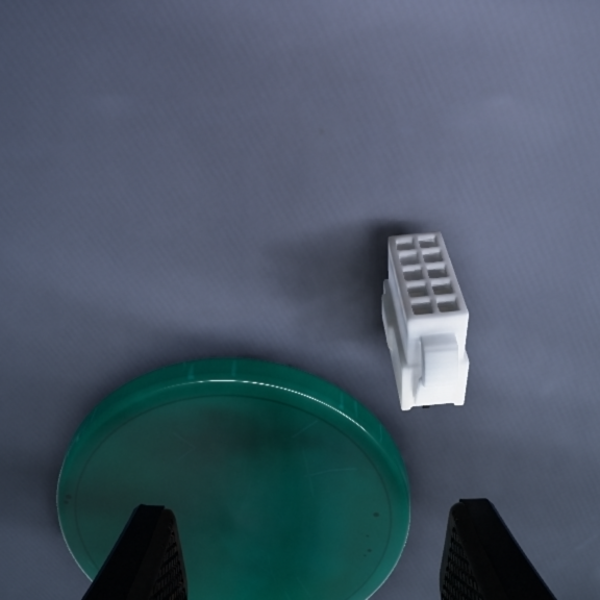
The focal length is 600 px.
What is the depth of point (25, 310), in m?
0.131
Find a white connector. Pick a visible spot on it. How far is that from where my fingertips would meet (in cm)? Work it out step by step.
Where the fingertips would meet: at (311, 539), depth ≈ 9.9 cm
White connector: at (420, 324), depth ≈ 9.8 cm
Forward = object depth - fingertip depth = 9.8 - 9.9 = -0.1 cm
Right of the fingertips ≈ 1.8 cm
Down from the fingertips ≈ -3.6 cm
Straight-line distance = √(forward² + right² + down²) = √((-0.1)² + 1.8² + (-3.6)²) = 4.0 cm
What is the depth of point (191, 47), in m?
0.108
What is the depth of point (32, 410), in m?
0.143
